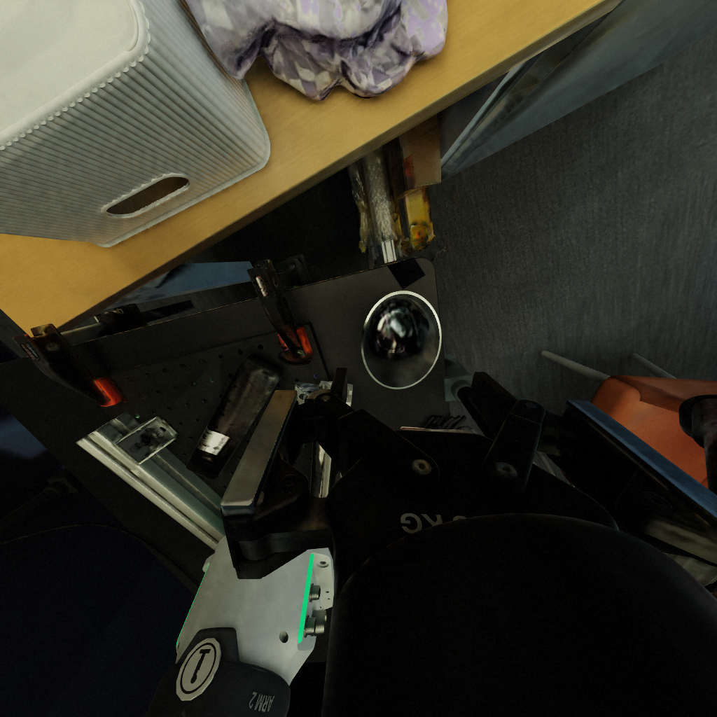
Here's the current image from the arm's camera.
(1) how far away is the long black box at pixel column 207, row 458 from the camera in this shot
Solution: 29.6 centimeters
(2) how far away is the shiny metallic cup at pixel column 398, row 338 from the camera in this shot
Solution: 26.5 centimeters
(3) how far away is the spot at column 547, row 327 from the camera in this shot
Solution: 109.9 centimeters
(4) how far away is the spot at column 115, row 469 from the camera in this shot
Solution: 29.1 centimeters
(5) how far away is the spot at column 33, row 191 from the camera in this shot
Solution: 19.6 centimeters
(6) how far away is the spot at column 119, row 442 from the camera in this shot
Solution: 27.7 centimeters
